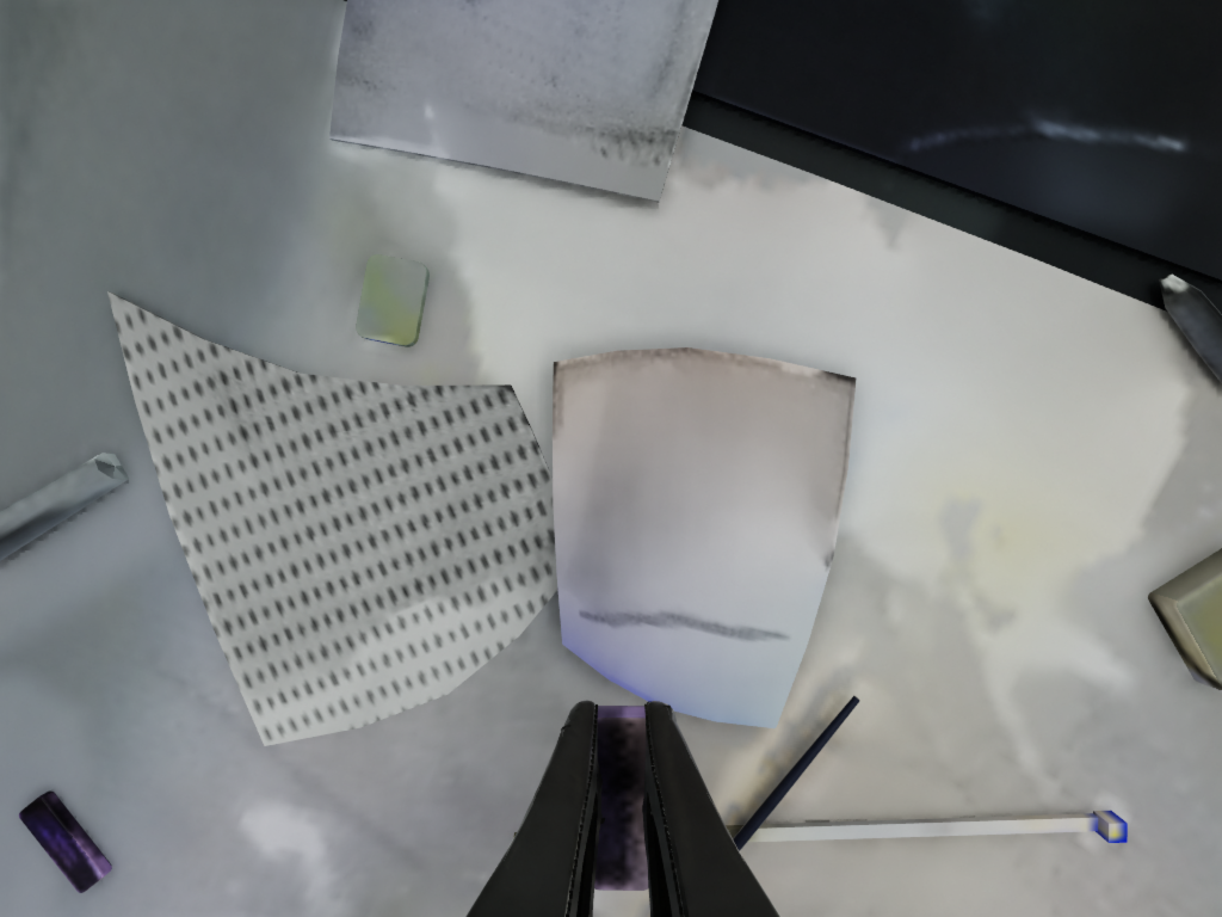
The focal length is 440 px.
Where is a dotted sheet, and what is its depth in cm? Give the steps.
Pixel: (298, 582)
Endpoints: (175, 532), (518, 401)
Size in the image = √((518 - 175)² + (532 - 401)²) = 367 px
Actual size ≈ 13.5 cm
Depth = focal length × actual size / size in the image = 440 × 13.5 / 367 = 16.2 cm
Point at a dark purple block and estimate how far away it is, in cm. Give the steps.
Pixel: (85, 856)
Endpoints: (33, 800), (97, 882)
Size in the image = √((97 - 33)² + (882 - 800)²) = 104 px
Actual size ≈ 3.9 cm
Depth = focal length × actual size / size in the image = 440 × 3.9 / 104 = 16.5 cm
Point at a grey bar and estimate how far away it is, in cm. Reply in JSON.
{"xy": [92, 478], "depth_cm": 15.6}
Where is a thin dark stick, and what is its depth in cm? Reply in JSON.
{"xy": [761, 812], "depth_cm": 15.3}
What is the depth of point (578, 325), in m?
0.156
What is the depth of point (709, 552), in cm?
15.0
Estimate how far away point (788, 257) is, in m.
0.153
